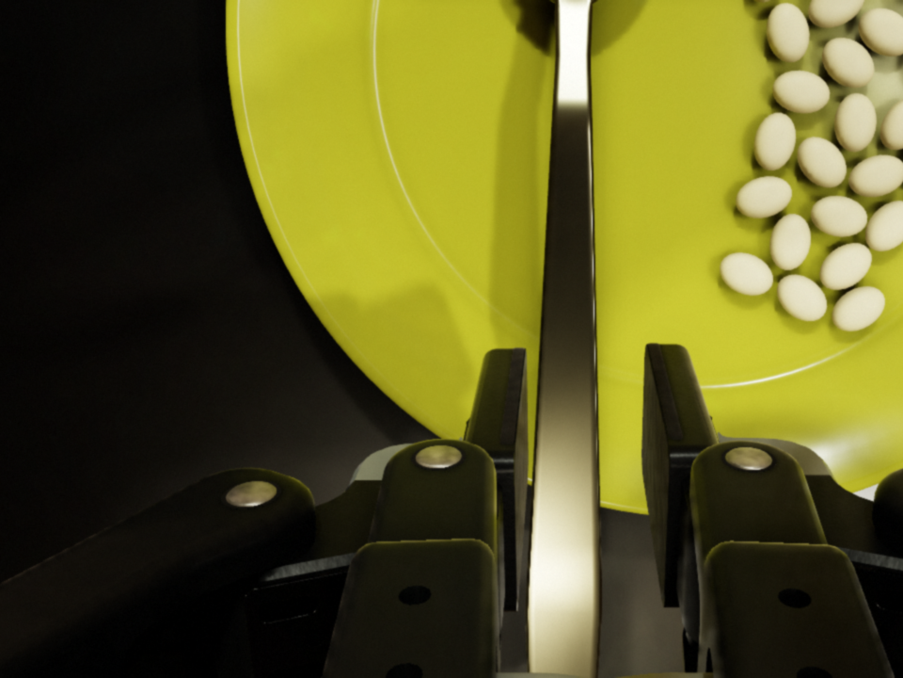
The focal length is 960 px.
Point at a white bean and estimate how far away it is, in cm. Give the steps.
Location: (825, 163)
Opposite edges: (801, 142), (841, 182)
Size in pixels = √((841 − 801)² + (182 − 142)²) = 57 px
Physical size ≈ 1.2 cm
Depth = focal length × physical size ÷ size in pixels = 960 × 1.2 ÷ 57 = 20.2 cm
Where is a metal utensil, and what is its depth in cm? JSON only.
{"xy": [573, 627], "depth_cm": 20.3}
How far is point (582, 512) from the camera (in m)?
0.199
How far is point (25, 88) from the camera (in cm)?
20.7
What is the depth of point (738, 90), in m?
0.205
